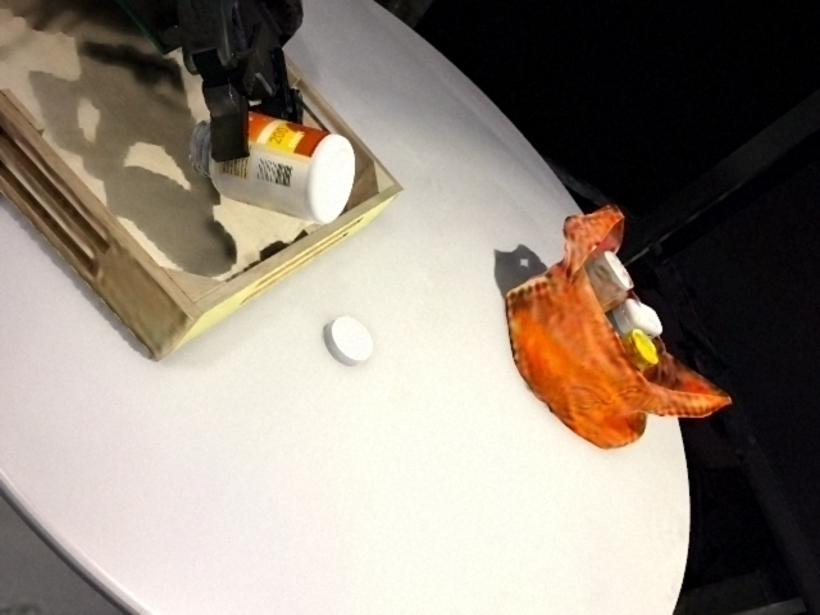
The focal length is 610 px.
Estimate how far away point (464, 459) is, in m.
0.502
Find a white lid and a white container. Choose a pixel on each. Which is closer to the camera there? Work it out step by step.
White lid: at (352, 345), depth: about 47.2 cm
White container: at (300, 181), depth: about 34.8 cm
Comparison: 34.8 < 47.2
Answer: white container
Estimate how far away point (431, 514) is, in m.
0.447
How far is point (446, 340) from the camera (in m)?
0.573
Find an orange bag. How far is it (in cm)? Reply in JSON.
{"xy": [582, 378], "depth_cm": 58.9}
